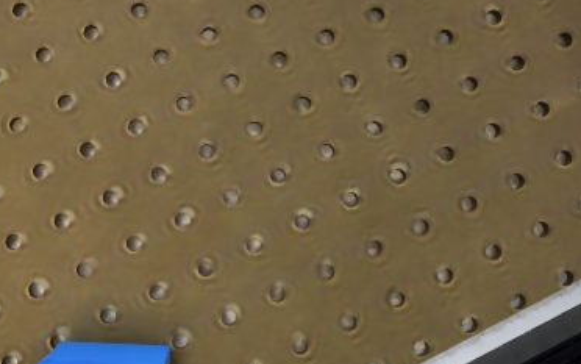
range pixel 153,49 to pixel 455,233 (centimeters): 16.8
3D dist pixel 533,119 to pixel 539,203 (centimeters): 4.0
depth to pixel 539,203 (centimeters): 24.7
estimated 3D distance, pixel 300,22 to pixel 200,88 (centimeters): 5.8
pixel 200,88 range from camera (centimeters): 22.3
